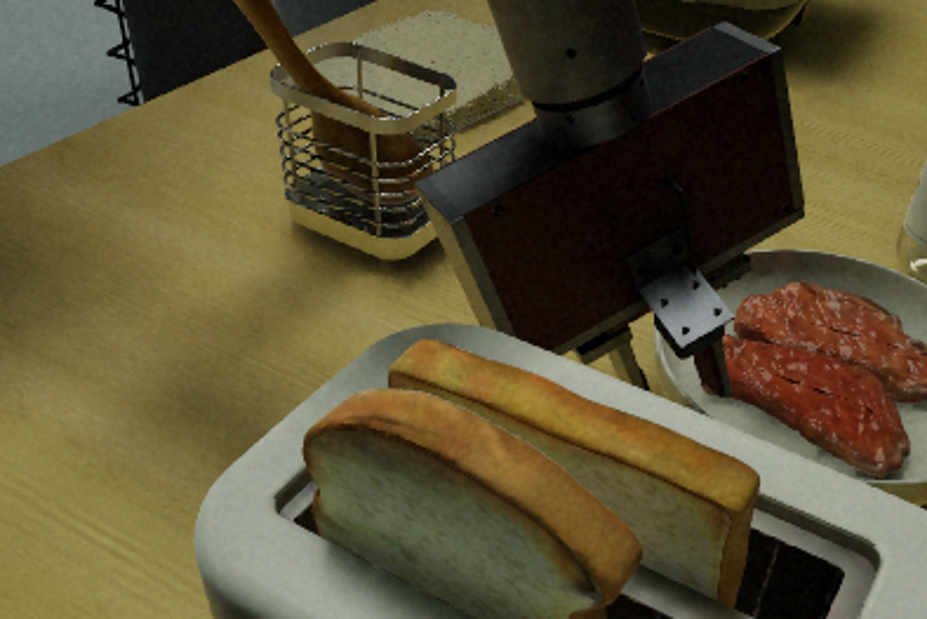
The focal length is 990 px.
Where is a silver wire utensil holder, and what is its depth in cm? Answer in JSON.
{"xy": [354, 229], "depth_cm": 62.3}
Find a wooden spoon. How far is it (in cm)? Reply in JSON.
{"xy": [264, 15], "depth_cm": 52.4}
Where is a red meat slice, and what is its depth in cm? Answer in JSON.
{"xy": [843, 420], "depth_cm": 53.9}
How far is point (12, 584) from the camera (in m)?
0.43
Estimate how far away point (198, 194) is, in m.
0.68
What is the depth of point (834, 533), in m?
0.28
